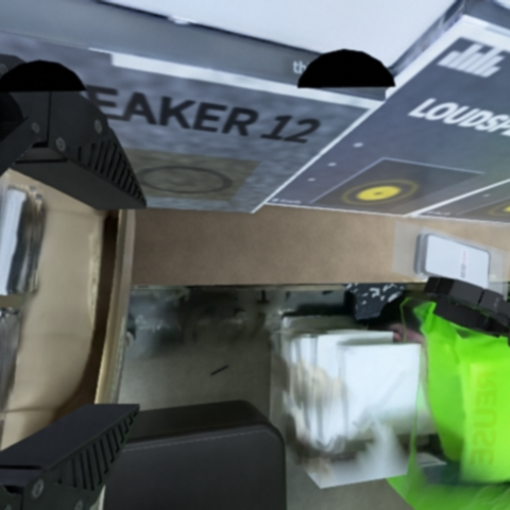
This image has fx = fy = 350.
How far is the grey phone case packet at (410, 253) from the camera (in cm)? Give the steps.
True size ~ 10.1 cm
Opposite edges: (409, 276), (413, 224)
Apparent size = sqrt((413 - 409)**2 + (276 - 224)**2) = 52 px
Distance from the camera = focal length * true size / apparent size = 350 * 10.1 / 52 = 68.0 cm
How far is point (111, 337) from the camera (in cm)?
27.0
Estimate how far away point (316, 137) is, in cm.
31.1
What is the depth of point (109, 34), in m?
0.199
